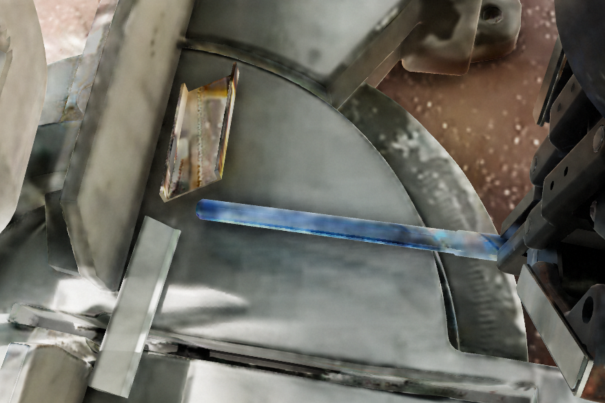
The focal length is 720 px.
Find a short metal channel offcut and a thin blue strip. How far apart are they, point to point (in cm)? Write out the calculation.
Short metal channel offcut: at (189, 172), depth ≈ 29.2 cm
Thin blue strip: at (405, 236), depth ≈ 25.5 cm
Offset across the image ≈ 8.4 cm
Depth offset = 29.2 − 25.5 = 3.7 cm
Distance = √(offset across the image² + depth offset²) = √(8.4² + 3.7²) = 9.2 cm
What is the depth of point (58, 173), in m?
0.278
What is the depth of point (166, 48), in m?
0.303
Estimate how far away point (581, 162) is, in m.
0.159
